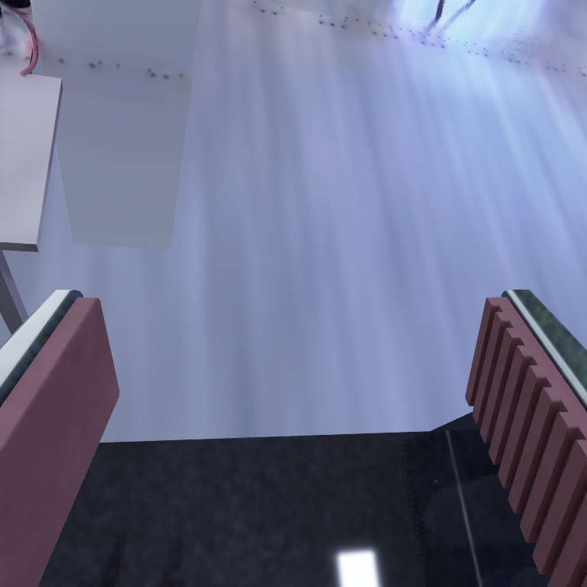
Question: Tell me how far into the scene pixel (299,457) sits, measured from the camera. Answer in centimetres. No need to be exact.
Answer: ~37 centimetres.

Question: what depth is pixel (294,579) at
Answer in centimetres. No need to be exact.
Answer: ~34 centimetres.

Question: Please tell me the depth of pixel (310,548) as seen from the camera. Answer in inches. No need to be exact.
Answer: ~14 inches.

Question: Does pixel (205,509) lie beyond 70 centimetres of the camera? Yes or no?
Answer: No.

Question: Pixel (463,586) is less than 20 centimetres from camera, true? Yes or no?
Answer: No.

